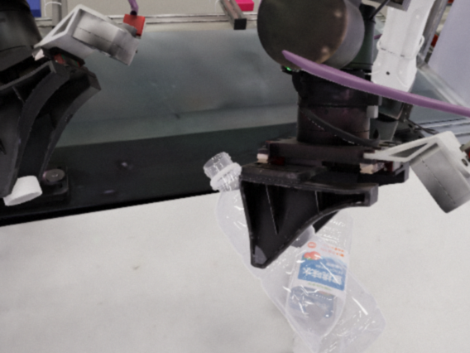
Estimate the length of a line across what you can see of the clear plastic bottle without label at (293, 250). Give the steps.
True span ~ 6.0 cm
Opposite edges: (258, 278), (315, 234)
Span in pixels = sqrt((315 - 258)**2 + (278 - 234)**2) = 72 px
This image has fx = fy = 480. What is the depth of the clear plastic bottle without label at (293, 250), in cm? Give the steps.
Distance = focal length * true span / span in pixels = 480 * 6.0 / 72 = 40.0 cm
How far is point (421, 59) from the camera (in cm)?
113.2
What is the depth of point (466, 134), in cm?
95.4
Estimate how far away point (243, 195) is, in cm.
35.8
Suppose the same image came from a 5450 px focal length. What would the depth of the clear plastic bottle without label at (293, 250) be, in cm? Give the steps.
Distance = focal length * true span / span in pixels = 5450 * 6.0 / 72 = 454.2 cm
